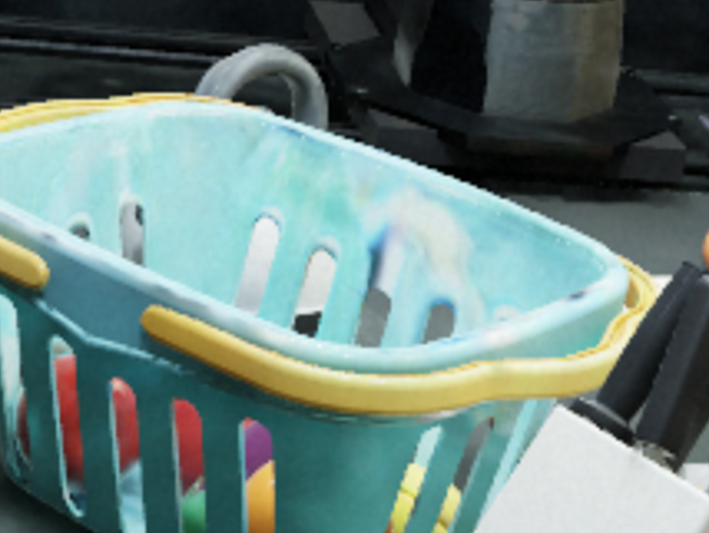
1. What is the distance between the camera and the spot at pixel (455, 61)? In centimeters, please. Answer in a sentence.
The spot at pixel (455, 61) sits 130.7 centimeters from the camera.
2. What is the distance between the camera and the spot at pixel (8, 67)? In centimeters, please. Answer in a sentence.
The spot at pixel (8, 67) sits 140.9 centimeters from the camera.
3. What is the distance between the camera and the spot at pixel (150, 484)? In centimeters, please. Answer in a sentence.
The spot at pixel (150, 484) sits 80.6 centimeters from the camera.
4. What is the distance between the camera and the spot at pixel (303, 163)? In centimeters, please. Answer in a sentence.
The spot at pixel (303, 163) sits 92.3 centimeters from the camera.
5. What is the distance between the camera and the spot at pixel (478, 395)? In centimeters, please. Answer in a sentence.
The spot at pixel (478, 395) sits 72.2 centimeters from the camera.
6. What is the distance between the camera and the spot at pixel (617, 468)? In centimeters, please. Answer in a sentence.
The spot at pixel (617, 468) sits 66.5 centimeters from the camera.
7. What is the direct line distance between the spot at pixel (455, 61) and the spot at pixel (478, 395)? In centimeters, please. Answer in a sentence.
The estimated distance from the spot at pixel (478, 395) to the spot at pixel (455, 61) is 60.7 centimeters.
